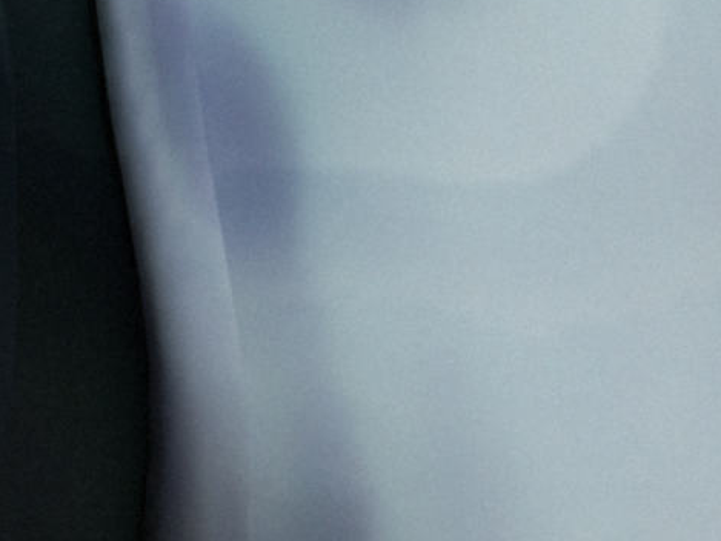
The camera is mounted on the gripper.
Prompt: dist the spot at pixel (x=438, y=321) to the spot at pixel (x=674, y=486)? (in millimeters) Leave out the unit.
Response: 22

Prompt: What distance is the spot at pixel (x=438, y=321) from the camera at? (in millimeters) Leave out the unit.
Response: 125

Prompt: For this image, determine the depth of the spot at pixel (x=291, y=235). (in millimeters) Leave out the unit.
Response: 123

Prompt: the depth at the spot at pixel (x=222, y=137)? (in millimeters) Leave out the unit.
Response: 121

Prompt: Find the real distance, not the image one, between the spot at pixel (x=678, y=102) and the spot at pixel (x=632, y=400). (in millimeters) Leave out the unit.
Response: 22

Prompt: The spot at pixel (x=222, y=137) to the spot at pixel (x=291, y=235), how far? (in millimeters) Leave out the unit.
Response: 8

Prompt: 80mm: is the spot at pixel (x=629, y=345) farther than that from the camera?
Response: yes

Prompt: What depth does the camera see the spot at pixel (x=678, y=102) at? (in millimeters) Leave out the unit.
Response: 128

